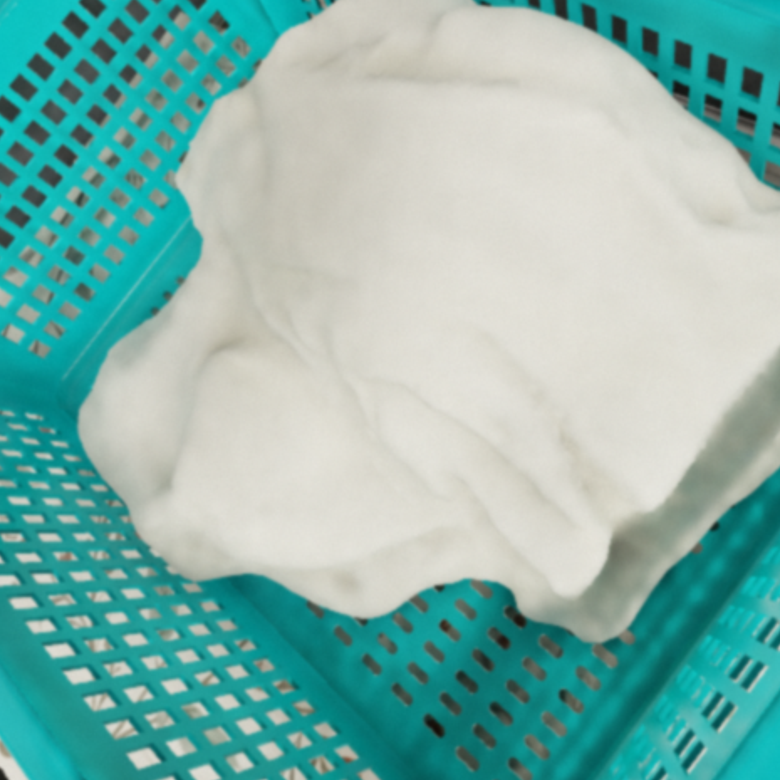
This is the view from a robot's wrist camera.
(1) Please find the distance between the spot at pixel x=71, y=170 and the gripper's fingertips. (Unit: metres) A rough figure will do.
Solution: 0.32m.
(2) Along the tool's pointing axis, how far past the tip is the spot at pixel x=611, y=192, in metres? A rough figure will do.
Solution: 0.16m.
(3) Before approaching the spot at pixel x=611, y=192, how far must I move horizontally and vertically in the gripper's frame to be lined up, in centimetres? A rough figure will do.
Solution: 5cm to the right / 4cm up.
